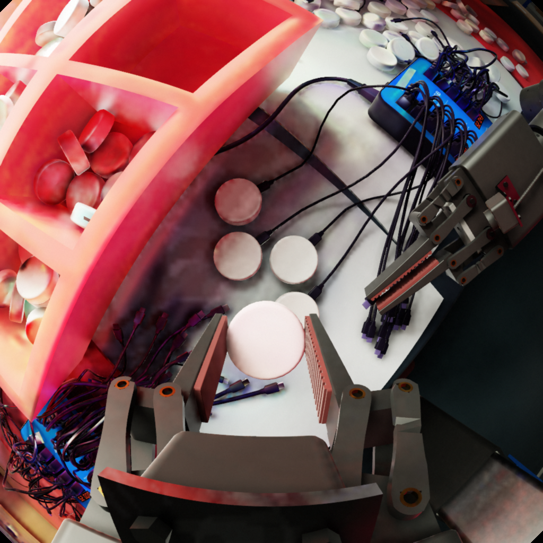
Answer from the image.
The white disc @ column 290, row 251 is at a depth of 26cm.
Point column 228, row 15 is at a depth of 17cm.
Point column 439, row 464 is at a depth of 30cm.
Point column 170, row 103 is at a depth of 14cm.
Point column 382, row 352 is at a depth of 27cm.
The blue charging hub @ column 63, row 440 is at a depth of 15cm.
